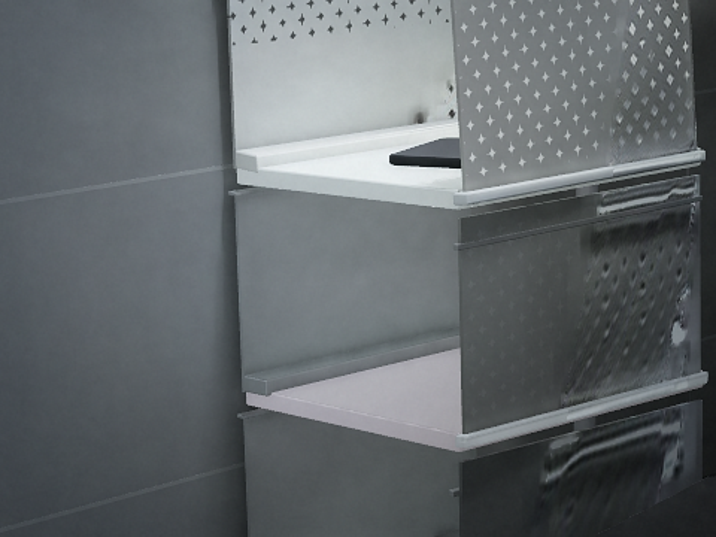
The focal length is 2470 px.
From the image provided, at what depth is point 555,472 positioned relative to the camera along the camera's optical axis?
231.3 centimetres

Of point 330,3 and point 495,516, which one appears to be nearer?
point 495,516

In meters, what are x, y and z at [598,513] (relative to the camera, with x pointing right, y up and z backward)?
(0.230, -0.234, -2.361)

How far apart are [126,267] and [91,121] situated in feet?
0.478

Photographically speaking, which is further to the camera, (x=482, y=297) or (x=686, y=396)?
(x=686, y=396)

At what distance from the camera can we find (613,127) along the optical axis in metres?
2.315

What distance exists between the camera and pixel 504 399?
2250 millimetres

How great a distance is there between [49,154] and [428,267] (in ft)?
1.670

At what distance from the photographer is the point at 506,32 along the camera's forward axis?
7.228 ft

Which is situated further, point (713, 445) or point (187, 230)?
point (713, 445)

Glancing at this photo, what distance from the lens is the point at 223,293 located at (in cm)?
241.8

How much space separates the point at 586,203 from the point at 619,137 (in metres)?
0.075

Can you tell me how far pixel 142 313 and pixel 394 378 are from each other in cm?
27.5

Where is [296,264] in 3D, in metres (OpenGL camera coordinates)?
(-0.062, 0.004, -2.462)

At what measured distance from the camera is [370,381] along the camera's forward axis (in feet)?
8.041

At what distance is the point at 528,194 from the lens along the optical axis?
2.250 m

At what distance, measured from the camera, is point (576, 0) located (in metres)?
2.267
